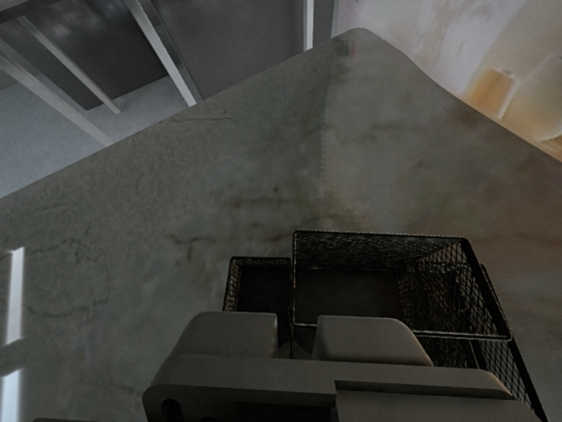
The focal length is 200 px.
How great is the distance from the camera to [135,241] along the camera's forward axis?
0.855 ft

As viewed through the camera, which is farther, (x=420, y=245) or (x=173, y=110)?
(x=173, y=110)

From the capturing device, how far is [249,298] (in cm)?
19.4

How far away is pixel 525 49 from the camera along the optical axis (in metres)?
0.220

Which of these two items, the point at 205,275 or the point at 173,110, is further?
the point at 173,110

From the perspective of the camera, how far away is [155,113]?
4.799ft

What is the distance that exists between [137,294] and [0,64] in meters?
1.207

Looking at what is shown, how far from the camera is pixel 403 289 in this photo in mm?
184

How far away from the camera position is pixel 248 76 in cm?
134.2

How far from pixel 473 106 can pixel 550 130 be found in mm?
82

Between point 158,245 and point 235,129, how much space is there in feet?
0.649

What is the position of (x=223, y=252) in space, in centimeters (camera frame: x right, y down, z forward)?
(-6.8, 4.9, 24.2)

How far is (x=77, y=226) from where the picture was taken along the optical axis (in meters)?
0.280

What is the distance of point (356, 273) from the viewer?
0.200 metres

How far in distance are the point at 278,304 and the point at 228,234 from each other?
4.07 inches

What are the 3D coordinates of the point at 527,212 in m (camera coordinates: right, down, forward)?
(0.267, 0.001, 0.221)

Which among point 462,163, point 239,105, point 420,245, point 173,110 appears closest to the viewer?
point 420,245
